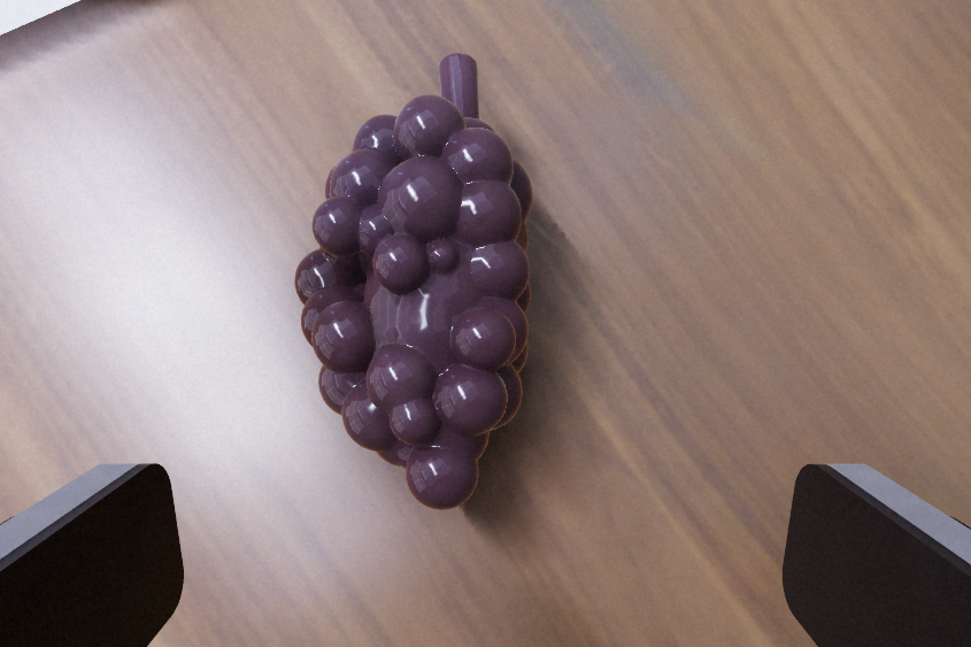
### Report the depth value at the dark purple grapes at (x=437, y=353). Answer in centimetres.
Depth: 17.7 centimetres.

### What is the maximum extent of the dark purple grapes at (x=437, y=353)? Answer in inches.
I'd guess 4.3 inches.

